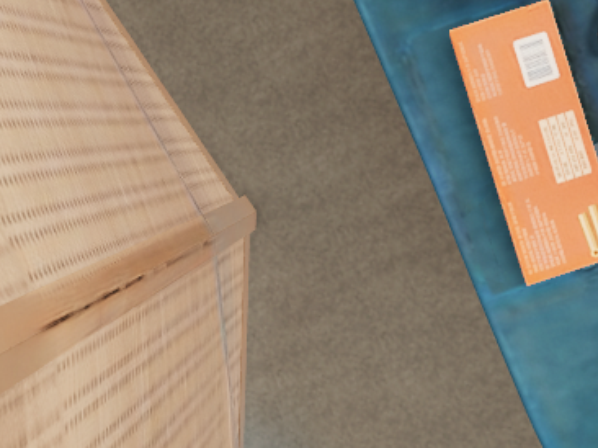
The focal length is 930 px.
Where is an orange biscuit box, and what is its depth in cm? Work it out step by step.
Location: (512, 82)
Endpoints: (498, 15), (576, 269)
Size in pixels = √((576 − 498)² + (269 − 15)²) = 266 px
Actual size ≈ 23.1 cm
Distance = focal length × actual size ÷ size in pixels = 930 × 23.1 ÷ 266 = 80.8 cm
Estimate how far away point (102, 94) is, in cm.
133.5
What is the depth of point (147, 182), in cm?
127.2
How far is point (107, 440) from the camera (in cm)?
97.1
